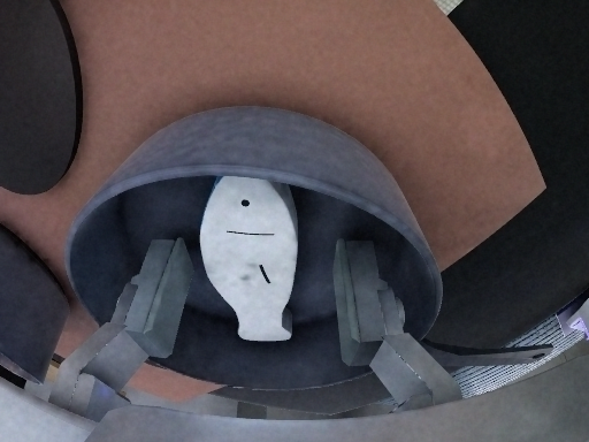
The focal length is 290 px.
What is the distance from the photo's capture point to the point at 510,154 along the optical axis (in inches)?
3.36

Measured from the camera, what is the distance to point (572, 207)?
0.504 ft

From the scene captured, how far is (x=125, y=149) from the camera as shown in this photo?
85 mm

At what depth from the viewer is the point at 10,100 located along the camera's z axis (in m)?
0.062

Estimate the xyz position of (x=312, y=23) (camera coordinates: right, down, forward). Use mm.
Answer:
(5, -51, 62)

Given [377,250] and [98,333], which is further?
[377,250]

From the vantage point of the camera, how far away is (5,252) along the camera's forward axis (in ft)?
0.325

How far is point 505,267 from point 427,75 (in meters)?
0.207

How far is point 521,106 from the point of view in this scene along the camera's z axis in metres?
0.110

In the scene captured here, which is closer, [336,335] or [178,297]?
[178,297]

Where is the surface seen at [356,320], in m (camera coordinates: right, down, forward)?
(0.016, 0.026, 0.070)

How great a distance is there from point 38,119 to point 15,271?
0.308ft

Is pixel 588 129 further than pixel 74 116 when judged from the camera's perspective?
Yes

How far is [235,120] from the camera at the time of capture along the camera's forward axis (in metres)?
0.061

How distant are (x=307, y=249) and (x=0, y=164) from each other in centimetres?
14.5

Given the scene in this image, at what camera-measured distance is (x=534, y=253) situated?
0.187m

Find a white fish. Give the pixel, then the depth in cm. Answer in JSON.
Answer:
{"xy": [232, 242], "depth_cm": 8.6}

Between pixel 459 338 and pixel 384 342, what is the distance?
303 mm
